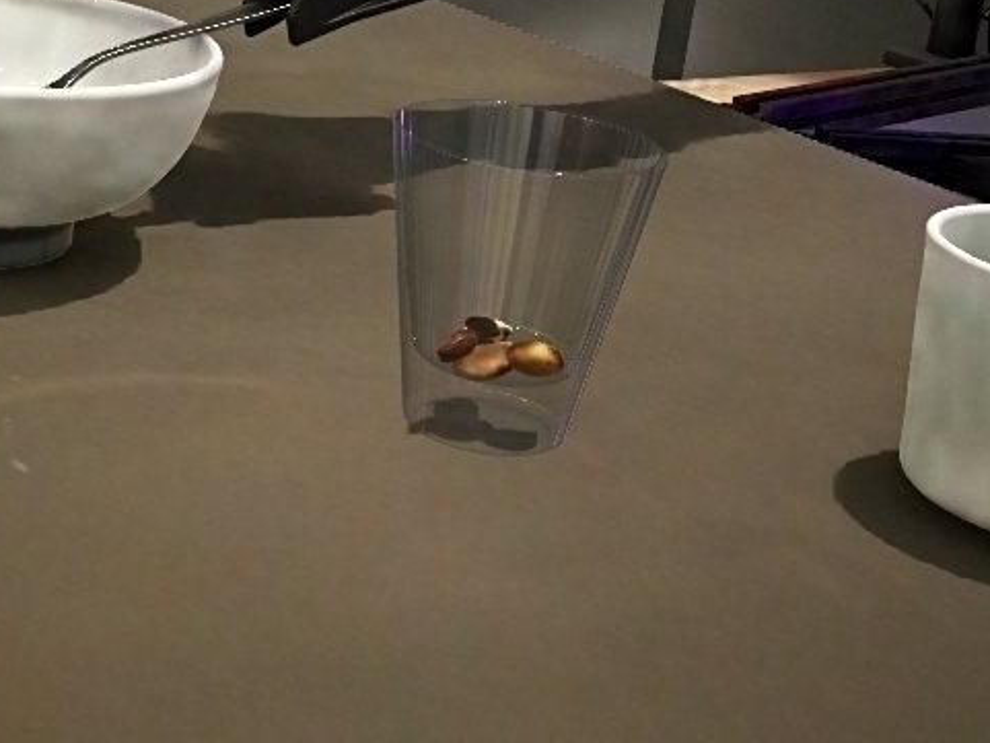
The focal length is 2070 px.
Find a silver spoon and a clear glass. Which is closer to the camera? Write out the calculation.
Silver spoon: pixel (270, 3), depth ≈ 72.7 cm
Clear glass: pixel (562, 227), depth ≈ 53.8 cm
Compare the depths: 53.8 < 72.7
Closer to the camera: clear glass
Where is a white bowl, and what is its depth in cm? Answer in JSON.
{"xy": [21, 157], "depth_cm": 61.8}
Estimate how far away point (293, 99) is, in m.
0.939
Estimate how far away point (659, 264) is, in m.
0.763
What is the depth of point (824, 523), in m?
0.556
